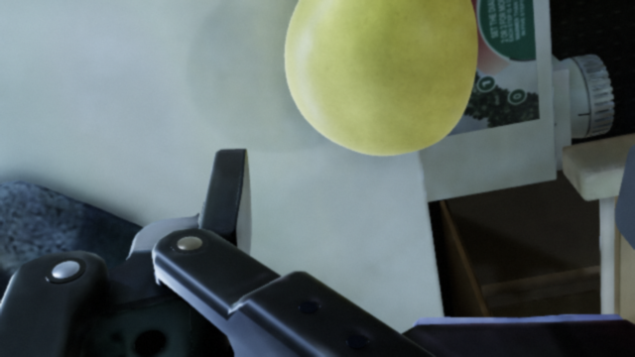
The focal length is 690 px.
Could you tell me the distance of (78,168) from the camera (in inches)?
11.75

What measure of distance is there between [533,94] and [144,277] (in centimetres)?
39.8

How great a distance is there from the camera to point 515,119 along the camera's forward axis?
0.472 metres

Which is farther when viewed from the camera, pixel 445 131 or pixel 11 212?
pixel 11 212

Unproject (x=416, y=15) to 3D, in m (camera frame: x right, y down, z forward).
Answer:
(0.030, -0.050, 0.210)

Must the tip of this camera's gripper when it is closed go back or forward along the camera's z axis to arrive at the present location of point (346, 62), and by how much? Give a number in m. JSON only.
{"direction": "forward", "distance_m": 0.046}

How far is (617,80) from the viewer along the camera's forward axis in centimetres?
110.9

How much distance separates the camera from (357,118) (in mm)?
228

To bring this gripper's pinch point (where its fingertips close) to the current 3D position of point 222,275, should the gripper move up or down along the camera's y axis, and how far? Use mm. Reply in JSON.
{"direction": "down", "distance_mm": 19}

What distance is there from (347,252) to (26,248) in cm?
14.2

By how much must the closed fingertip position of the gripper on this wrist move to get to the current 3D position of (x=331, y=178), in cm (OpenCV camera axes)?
(-2.1, 0.5, 13.2)

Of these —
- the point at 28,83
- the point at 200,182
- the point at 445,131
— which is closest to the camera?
the point at 445,131

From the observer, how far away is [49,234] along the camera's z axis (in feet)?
0.968

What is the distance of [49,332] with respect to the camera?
3.64 inches

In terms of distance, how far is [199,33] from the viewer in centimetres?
27.3

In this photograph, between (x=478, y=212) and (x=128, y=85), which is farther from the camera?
(x=478, y=212)

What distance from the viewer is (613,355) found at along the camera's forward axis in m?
0.092

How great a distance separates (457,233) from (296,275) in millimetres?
929

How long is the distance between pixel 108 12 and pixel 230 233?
17.8 centimetres

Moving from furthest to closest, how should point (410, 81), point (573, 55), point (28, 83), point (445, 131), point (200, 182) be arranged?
point (573, 55)
point (200, 182)
point (28, 83)
point (445, 131)
point (410, 81)

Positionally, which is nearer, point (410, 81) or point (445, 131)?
point (410, 81)

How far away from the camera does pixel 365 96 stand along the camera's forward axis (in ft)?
0.725

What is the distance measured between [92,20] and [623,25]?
99.3cm

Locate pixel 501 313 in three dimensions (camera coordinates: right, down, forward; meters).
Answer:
(0.217, 0.160, 0.810)

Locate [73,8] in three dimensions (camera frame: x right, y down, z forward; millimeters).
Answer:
(-95, -66, 267)

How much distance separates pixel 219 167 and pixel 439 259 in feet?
3.772

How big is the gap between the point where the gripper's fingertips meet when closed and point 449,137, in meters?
0.315
